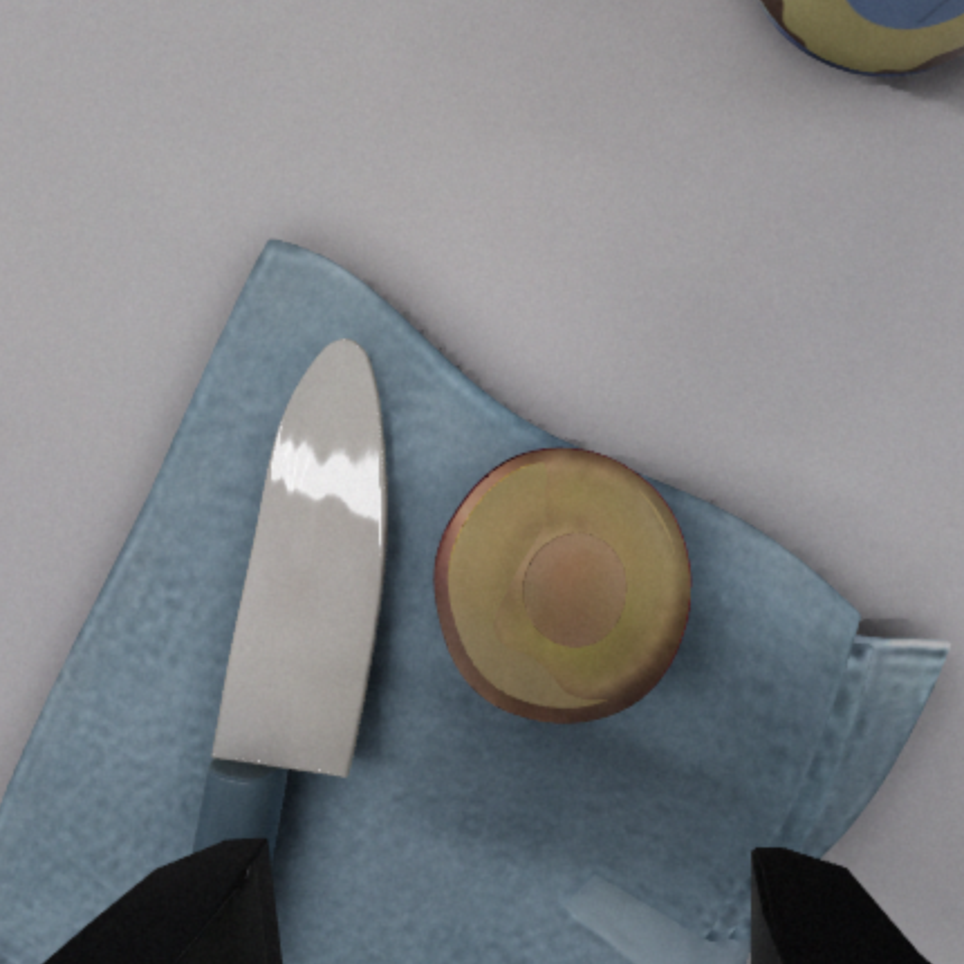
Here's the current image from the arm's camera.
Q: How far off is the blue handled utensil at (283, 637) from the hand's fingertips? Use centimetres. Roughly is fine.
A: 7cm
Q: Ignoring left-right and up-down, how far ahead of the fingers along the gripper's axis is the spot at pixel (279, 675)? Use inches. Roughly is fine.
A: 2in
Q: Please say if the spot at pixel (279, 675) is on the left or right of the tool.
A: left
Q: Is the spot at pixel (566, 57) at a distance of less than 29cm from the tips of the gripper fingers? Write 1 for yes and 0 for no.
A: 1
